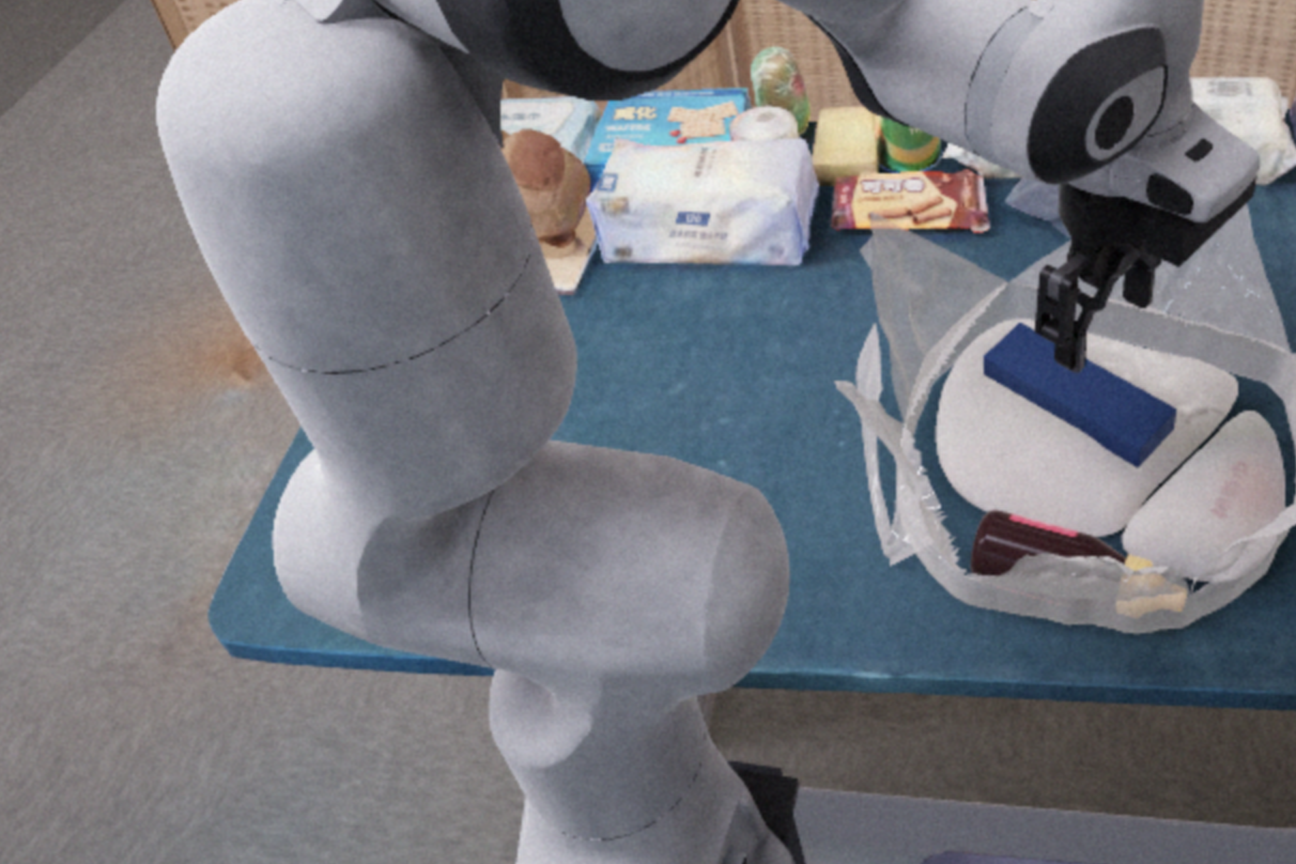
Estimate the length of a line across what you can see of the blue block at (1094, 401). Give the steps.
Real size ≈ 15.9 cm
Edge pixels: (996, 342), (1163, 442)
Size in pixels = √((1163 − 996)² + (442 − 342)²) = 195 px
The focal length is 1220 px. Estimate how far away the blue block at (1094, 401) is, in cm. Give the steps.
Depth = focal length × real size / size in pixels = 1220 × 15.9 / 195 = 99.5 cm
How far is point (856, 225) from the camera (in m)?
1.257
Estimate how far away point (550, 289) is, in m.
0.476
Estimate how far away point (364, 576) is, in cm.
53.0
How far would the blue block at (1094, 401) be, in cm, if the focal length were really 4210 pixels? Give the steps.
Depth = focal length × real size / size in pixels = 4210 × 15.9 / 195 = 343.3 cm
